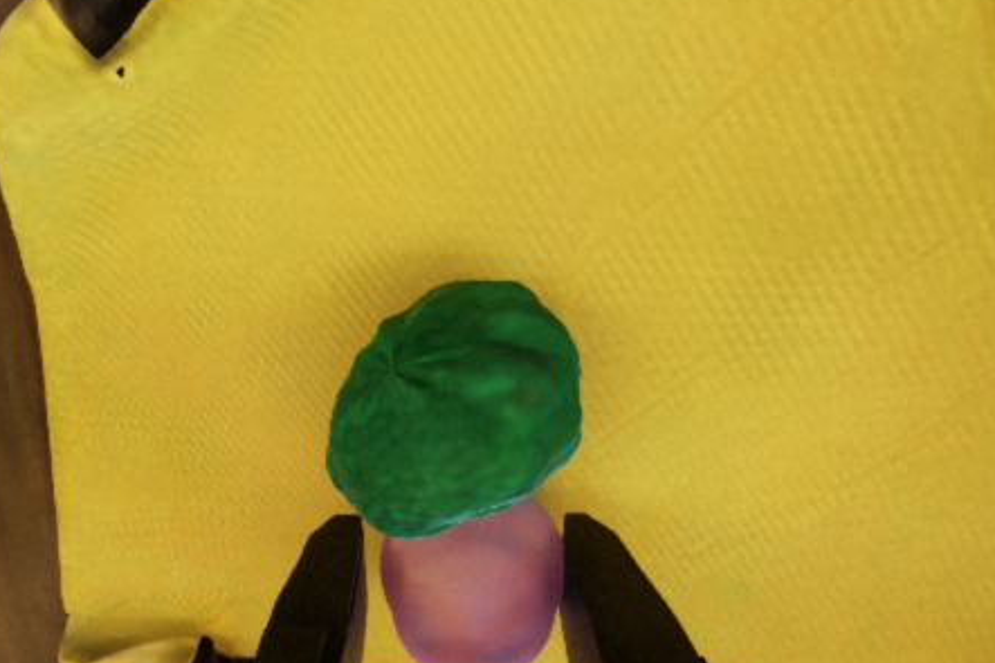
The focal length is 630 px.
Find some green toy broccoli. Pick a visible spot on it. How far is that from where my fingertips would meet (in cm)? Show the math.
Where the fingertips would meet: at (463, 555), depth: about 15.1 cm
Green toy broccoli: at (434, 380), depth: about 10.8 cm
Forward = object depth - fingertip depth = 10.8 - 15.1 = -4.3 cm
Right of the fingertips: about -0.7 cm
Down from the fingertips: about -4.8 cm
Total distance = sqrt(forward^2 + right^2 + down^2) = sqrt((-4.3)^2 + (-0.7)^2 + (-4.8)^2) = 6.5 cm
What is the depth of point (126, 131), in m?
0.130
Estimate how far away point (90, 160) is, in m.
0.131
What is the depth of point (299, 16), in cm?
12.6
